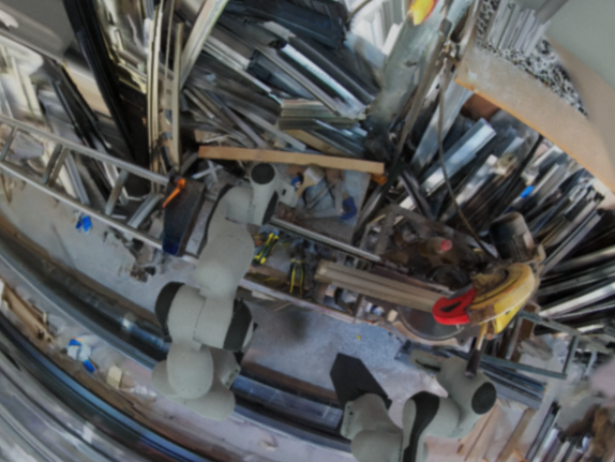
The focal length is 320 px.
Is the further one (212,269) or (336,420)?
(336,420)

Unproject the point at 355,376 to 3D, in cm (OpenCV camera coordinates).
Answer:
(21.0, 65.1, 130.6)

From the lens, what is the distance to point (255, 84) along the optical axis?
110.0 cm

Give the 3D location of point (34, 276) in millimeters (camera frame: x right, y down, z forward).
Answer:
(-1778, 287, 1519)

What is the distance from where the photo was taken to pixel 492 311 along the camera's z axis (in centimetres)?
68.0

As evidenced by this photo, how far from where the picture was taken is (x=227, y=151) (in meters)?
1.21

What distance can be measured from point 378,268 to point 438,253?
227mm

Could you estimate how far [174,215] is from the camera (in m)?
1.04

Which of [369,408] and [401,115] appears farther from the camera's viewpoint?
[401,115]

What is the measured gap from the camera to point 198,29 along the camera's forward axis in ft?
2.91

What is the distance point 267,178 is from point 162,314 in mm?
462

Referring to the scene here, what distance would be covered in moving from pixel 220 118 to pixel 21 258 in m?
1.76

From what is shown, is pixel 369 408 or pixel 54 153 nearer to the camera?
pixel 369 408

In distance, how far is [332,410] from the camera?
1589 mm

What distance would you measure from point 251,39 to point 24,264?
2.02m

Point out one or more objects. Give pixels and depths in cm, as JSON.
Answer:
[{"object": "long wooden strip", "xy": [350, 162], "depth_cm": 121.5}, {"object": "yellow miter saw", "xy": [512, 283], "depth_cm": 70.5}]

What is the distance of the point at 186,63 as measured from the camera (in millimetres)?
1029

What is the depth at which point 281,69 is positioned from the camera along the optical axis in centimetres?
104.2
